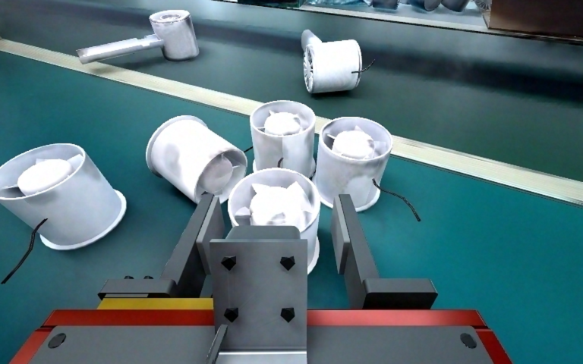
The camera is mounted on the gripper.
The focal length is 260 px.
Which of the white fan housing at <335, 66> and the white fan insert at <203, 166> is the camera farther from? white fan housing
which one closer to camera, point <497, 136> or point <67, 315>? point <67, 315>
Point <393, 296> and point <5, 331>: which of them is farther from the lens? point <5, 331>
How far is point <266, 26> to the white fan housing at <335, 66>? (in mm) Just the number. 310
